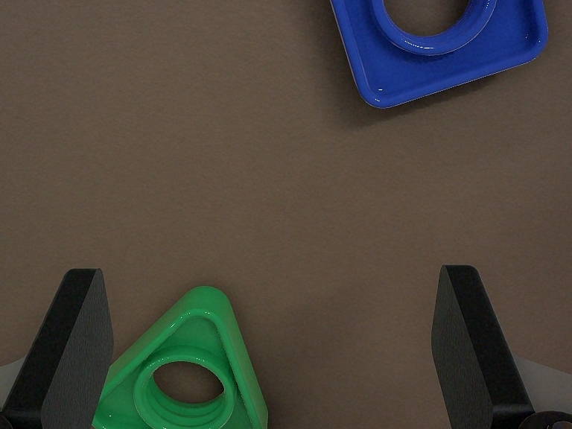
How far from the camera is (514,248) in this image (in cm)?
18.5

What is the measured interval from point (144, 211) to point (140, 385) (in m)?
0.047

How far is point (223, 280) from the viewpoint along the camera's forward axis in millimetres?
191

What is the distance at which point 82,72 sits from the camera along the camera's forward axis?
171mm

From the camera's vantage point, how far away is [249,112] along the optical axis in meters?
0.174

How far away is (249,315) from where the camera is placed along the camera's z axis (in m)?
0.194

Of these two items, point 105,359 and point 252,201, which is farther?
point 252,201

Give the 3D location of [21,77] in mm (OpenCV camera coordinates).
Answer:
(-66, -34, 172)

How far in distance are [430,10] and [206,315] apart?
0.093m

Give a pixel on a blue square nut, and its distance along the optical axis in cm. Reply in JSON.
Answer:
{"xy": [380, 59], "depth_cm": 15.8}

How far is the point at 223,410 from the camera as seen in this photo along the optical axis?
190mm

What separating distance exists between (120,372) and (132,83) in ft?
0.251

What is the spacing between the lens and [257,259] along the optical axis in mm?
188

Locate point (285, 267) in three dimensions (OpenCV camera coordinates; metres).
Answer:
(0.000, 0.015, 0.189)

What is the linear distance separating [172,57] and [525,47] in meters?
0.083

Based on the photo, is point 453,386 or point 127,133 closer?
point 453,386

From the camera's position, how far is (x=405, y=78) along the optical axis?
0.160 metres

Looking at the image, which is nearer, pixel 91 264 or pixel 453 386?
pixel 453 386
